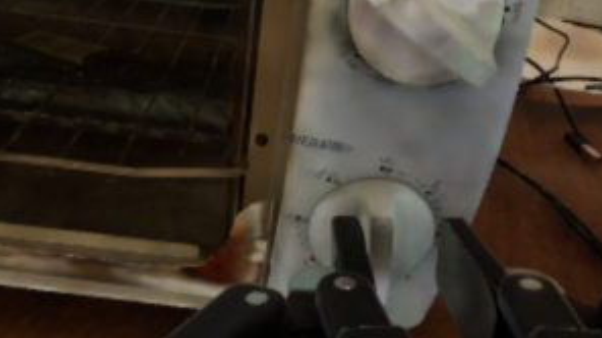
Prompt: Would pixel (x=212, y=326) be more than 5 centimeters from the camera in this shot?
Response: Yes

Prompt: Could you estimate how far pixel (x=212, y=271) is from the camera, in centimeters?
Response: 20.3 centimeters from the camera.

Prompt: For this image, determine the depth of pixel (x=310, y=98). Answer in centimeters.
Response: Estimated at 16.9 centimeters.

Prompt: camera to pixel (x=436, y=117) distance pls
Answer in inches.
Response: Estimated at 6.8 inches.

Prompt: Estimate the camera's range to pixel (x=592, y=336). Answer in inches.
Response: Looks like 3.8 inches.

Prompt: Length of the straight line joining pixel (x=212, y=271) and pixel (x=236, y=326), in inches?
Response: 3.9 inches or so.

